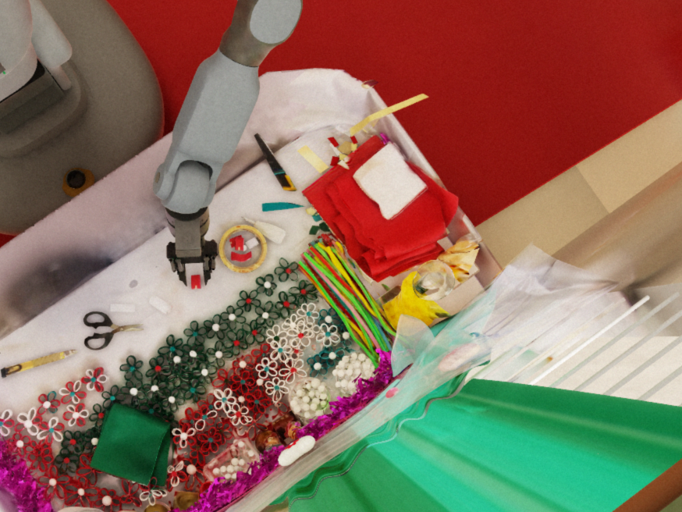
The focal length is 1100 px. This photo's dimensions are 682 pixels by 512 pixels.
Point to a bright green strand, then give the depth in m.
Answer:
(378, 338), 2.075 m

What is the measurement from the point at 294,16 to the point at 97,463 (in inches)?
36.03

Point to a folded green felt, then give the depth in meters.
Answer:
[138,442], 2.042 meters

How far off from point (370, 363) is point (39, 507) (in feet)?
2.22

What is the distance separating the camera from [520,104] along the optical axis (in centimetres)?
279.9

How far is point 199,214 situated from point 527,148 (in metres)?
1.17

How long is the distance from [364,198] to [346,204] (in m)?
0.04

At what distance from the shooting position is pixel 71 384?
6.797 feet

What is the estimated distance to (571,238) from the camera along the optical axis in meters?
2.79

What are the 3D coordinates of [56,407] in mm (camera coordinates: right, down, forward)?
(-535, 285, 2066)

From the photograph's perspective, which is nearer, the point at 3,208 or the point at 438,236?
the point at 438,236

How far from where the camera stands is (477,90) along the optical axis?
9.161 ft

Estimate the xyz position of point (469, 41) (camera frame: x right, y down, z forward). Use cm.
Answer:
(32.7, -54.6, 280.1)

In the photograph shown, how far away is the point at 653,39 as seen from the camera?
9.326 ft

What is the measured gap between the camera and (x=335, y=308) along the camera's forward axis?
6.889 ft

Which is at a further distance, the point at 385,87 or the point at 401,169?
the point at 385,87

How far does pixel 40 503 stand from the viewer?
2.06 m

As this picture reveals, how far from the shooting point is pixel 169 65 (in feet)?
8.96
